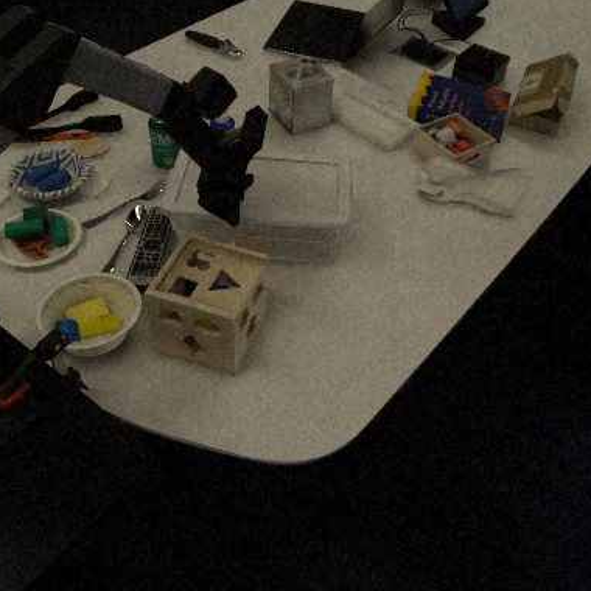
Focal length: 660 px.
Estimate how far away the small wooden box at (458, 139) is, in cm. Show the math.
Physical size ≈ 18.3 cm
Edges: (415, 133), (494, 144)
Apparent size = √((494 − 415)² + (144 − 133)²) = 80 px
Distance = focal length × physical size / apparent size = 660 × 18.3 / 80 = 151.0 cm
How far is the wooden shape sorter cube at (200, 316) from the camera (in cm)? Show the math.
Physical size ≈ 19.6 cm
Edges: (187, 362), (223, 242)
Apparent size = √((223 − 187)² + (362 − 242)²) = 125 px
Distance = focal length × physical size / apparent size = 660 × 19.6 / 125 = 103.5 cm
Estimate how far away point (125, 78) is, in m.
0.846
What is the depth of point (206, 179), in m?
1.051
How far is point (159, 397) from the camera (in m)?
1.002
